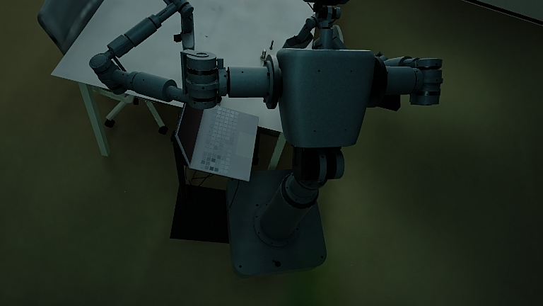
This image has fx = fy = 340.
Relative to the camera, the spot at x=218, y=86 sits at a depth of three feet.
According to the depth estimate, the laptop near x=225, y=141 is five feet from the camera.
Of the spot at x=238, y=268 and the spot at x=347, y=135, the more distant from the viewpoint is the spot at x=238, y=268.
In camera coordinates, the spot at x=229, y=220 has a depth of six feet.
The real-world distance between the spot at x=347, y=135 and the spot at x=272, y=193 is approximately three feet.
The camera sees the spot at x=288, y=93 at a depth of three feet.
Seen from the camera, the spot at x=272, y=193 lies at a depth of six feet.
